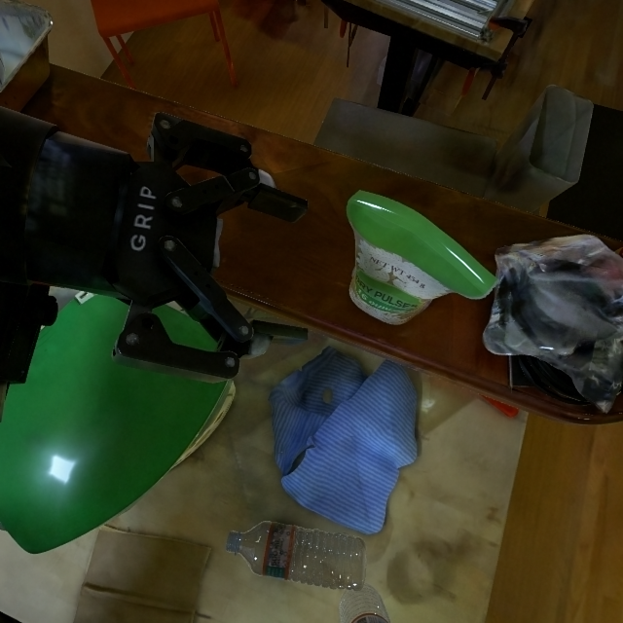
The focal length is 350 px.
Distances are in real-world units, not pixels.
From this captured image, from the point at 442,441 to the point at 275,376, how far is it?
29.3 cm

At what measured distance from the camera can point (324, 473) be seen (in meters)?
0.521

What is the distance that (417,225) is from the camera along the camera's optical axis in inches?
10.82

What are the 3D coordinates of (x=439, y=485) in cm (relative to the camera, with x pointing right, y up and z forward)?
(20.1, -27.3, 55.8)

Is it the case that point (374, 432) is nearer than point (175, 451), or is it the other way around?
point (175, 451)

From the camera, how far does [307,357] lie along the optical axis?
61.6 centimetres

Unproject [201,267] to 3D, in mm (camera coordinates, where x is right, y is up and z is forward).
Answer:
(-57, 23, 184)

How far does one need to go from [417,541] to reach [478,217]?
0.492 meters

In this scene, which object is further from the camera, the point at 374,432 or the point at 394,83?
the point at 394,83

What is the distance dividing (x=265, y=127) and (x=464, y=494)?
1885 millimetres

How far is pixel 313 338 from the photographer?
0.626m

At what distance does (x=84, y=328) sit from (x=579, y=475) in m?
1.736

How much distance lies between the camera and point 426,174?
121.8 centimetres

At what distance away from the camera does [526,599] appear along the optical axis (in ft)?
4.133

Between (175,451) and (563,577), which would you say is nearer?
(175,451)

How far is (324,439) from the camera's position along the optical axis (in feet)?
1.736

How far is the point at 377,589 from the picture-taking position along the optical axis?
519 millimetres
